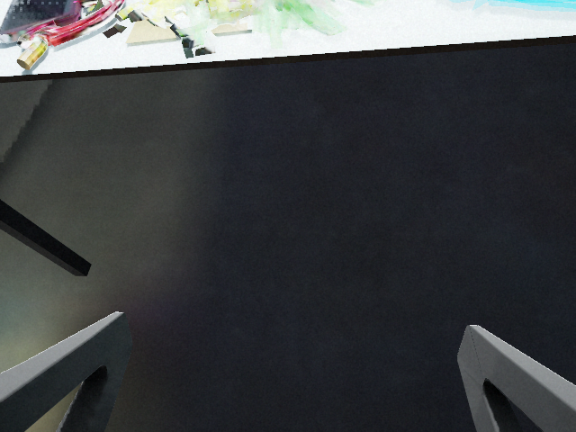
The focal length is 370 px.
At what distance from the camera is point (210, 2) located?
0.344 meters

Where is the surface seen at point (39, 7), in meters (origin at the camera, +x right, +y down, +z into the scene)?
(-0.271, -0.227, 0.400)

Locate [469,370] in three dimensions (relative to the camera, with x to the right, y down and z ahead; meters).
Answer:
(0.051, 0.044, 0.104)

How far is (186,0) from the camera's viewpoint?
0.366 metres

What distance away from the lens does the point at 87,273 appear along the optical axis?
1.094 metres

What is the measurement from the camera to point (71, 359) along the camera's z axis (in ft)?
0.273

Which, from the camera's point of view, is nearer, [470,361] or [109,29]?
[470,361]

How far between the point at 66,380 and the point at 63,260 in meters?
1.080

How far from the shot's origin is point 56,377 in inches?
3.09

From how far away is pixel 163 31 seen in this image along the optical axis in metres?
0.354

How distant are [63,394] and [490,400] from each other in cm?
10.3

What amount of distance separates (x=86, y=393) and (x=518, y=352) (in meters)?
0.109

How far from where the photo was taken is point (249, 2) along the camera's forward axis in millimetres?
336

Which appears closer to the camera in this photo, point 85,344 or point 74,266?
point 85,344

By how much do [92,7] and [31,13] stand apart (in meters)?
0.066

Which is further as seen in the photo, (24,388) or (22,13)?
(22,13)

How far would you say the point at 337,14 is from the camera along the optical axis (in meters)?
0.324
